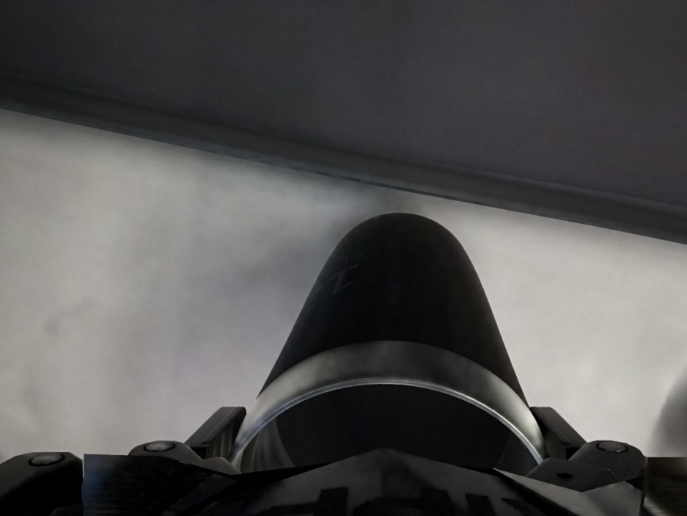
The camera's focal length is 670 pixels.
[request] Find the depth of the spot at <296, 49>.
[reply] 255 millimetres
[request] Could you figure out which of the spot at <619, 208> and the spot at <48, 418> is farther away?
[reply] the spot at <48, 418>
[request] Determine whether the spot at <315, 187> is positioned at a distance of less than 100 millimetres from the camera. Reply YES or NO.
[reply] NO
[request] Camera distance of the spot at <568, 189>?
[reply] 268 millimetres
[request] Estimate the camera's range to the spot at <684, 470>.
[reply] 48 millimetres
